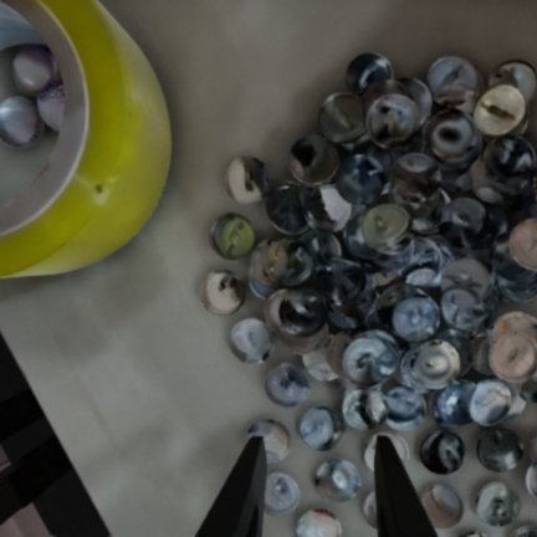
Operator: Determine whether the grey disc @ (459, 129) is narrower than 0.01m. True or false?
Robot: false
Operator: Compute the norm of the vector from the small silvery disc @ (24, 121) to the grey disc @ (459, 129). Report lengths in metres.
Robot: 0.182m or so.
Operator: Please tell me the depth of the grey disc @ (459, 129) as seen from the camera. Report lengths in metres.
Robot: Estimated at 0.167m.
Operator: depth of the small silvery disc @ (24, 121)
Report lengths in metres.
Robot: Approximately 0.179m.
